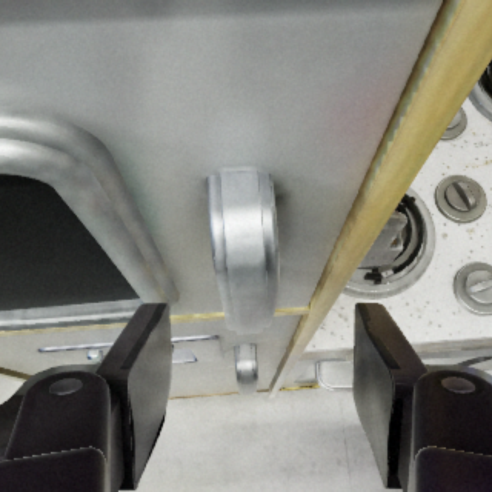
how much do we translate the arm in the plane at right angles to the fingers to target point column 266, row 134
Answer in inches.
0.0 inches right; 1.9 inches up.
lateral offset of the hob knob at pixel column 475, row 288 from the gripper fingers? Answer in inches.
7.8 inches right.
how much to move the arm left or right and up or down so it lines up with point column 297, row 160
Answer in inches.
0.4 inches right; 1.6 inches up.
Is point column 242, row 363 located at the right of the gripper, in this picture?
No.
Estimate the camera's range to the hob knob at pixel column 475, row 288. Answer in inches.
Around 19.3 inches.
What is the depth gap between the gripper fingertips and point column 297, row 160, along the approach direction only? Answer in inches.
Around 1.0 inches.
